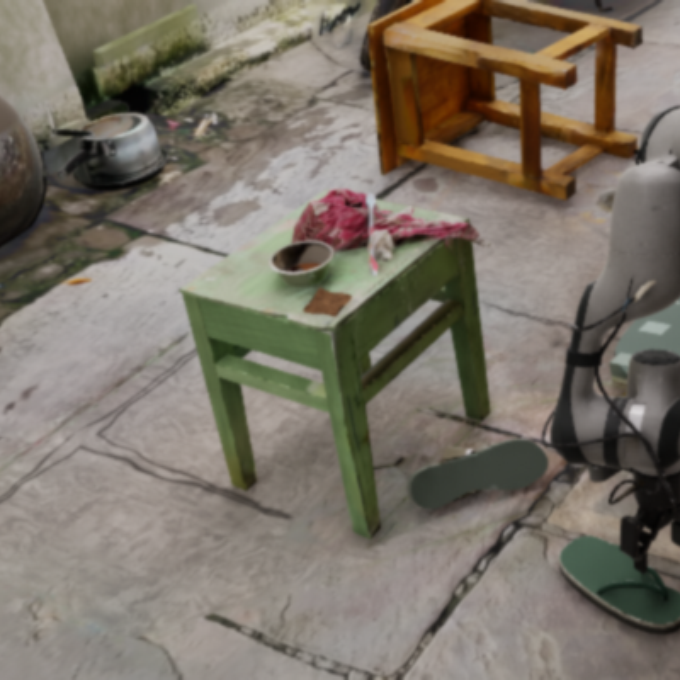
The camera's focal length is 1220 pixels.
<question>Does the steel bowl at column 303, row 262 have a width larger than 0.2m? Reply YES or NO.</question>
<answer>NO.</answer>
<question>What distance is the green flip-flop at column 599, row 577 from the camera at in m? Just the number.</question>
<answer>1.94</answer>
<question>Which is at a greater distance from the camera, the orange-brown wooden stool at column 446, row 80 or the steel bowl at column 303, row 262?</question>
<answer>orange-brown wooden stool</answer>
